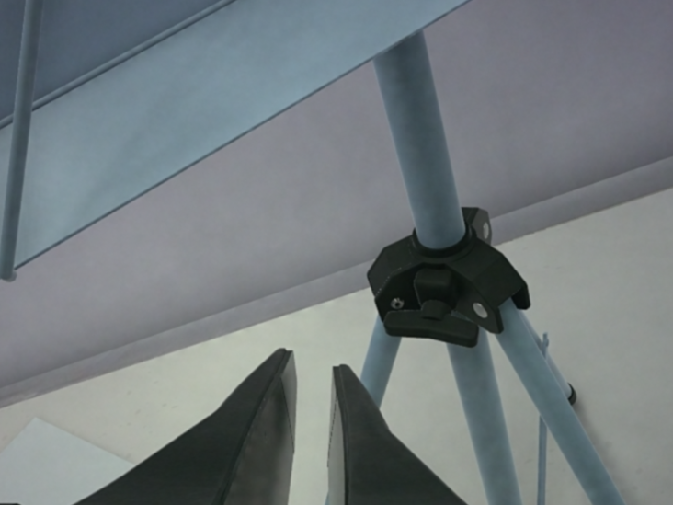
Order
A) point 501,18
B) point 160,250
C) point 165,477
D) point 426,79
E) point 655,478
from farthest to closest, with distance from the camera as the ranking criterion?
point 160,250, point 501,18, point 655,478, point 426,79, point 165,477

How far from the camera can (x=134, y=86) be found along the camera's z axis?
18.0 centimetres

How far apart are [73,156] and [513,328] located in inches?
7.77

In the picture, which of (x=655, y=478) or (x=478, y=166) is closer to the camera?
(x=655, y=478)

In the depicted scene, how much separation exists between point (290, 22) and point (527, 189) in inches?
24.93

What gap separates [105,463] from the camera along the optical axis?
685 millimetres

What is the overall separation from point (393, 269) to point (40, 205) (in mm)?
177

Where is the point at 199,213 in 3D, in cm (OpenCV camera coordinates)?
(-12.3, -3.5, 73.0)

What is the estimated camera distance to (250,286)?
0.79 m

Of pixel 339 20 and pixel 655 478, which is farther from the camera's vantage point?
pixel 655 478

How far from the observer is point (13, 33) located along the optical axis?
171mm

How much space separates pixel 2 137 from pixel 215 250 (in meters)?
0.58

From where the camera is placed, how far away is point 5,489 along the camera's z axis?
692mm

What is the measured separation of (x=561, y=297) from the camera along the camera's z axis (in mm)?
692

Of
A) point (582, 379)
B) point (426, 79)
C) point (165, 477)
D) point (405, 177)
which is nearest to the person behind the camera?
point (165, 477)

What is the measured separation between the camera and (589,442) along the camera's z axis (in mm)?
336

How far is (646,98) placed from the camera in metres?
0.75

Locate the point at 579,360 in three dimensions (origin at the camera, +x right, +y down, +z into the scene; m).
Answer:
(0.192, 0.085, 0.638)

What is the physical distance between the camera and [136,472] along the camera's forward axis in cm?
8.9

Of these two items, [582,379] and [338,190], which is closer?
[582,379]

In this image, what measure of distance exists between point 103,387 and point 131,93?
0.63 meters

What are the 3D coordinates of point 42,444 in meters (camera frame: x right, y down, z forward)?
(-0.262, 0.171, 0.721)

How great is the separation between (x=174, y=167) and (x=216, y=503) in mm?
100
